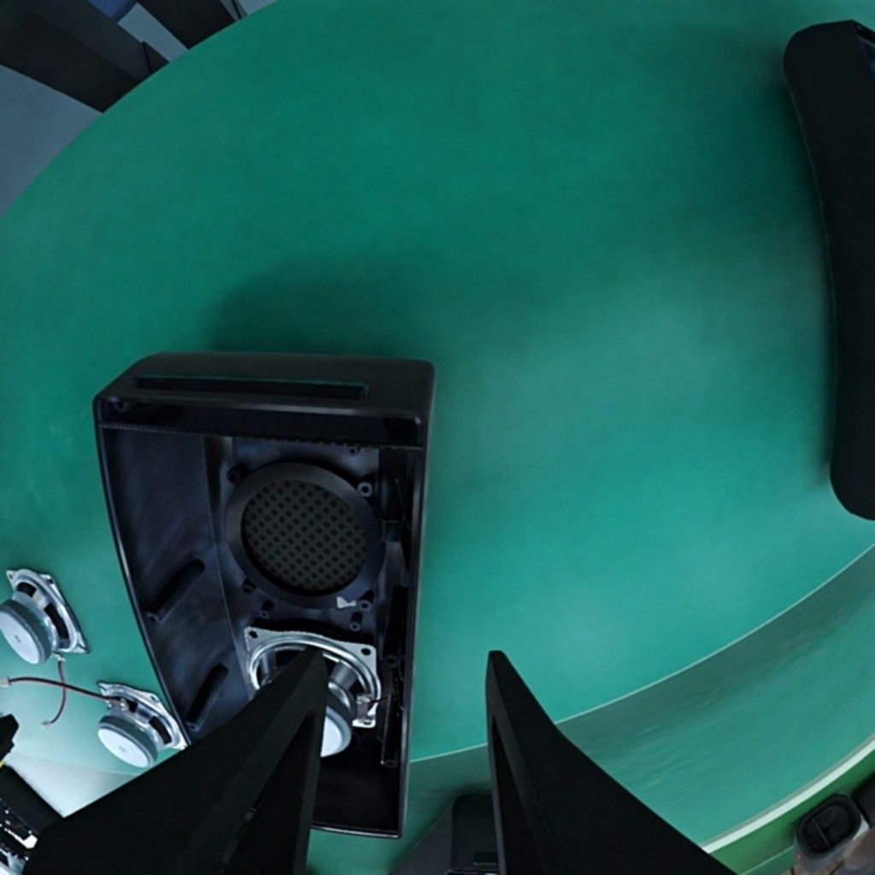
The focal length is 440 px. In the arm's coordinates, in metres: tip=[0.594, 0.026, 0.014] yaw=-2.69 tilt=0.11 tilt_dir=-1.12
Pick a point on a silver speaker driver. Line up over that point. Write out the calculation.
Silver speaker driver: at (46, 619)
Going straight down, the gripper lands at: (409, 613)
Error right in the image: about -0.235 m
Error up in the image: about -0.079 m
Image right, in the arm's axes = (cos(yaw), sin(yaw)) = (cos(-2.69), sin(-2.69)) = (-0.900, -0.436)
Image up, in the arm's axes = (-sin(yaw), cos(yaw)) = (0.436, -0.900)
Move = error right * image right + error up * image up = -0.235 * (-0.900, -0.436) + (-0.079) * (0.436, -0.900) = (0.177, 0.174) m
Target = tip + move = (0.594, 0.026) + (0.177, 0.174) = (0.771, 0.200) m
Length of the move = sqrt(0.177^2 + 0.174^2) = 0.248 m
Lined up before the move (within 0.02 m)? 0.248 >= 0.02, so no
